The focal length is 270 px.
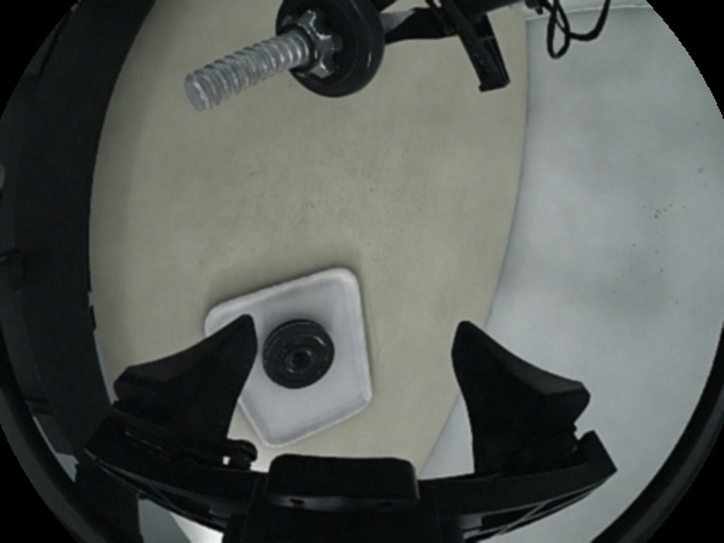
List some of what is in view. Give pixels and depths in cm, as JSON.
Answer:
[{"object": "black weight plate", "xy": [290, 334], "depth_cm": 29.1}, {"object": "silver collar nut", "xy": [310, 26], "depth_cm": 11.1}, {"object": "silver dumbbell bar", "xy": [238, 67], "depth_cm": 10.0}]

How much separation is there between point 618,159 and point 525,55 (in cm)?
36.0

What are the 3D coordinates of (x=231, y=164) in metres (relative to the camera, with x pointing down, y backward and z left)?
(-0.109, -0.239, 0.133)

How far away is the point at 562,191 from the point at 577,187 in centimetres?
3.7

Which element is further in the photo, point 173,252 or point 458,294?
point 458,294

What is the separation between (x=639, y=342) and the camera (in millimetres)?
283

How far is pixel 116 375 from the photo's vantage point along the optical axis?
214 mm

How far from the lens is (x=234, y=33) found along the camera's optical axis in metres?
0.19

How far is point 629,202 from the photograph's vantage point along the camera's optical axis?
0.31 meters

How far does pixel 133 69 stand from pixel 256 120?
0.517 feet

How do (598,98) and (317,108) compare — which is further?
(598,98)

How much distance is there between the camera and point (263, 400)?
1.076 ft

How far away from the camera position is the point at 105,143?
15.8 cm

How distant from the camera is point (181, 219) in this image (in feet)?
0.75

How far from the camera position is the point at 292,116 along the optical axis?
0.837 ft

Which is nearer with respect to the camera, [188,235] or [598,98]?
[188,235]

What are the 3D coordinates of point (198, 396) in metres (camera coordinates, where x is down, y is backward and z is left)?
(0.041, -0.071, 0.054)
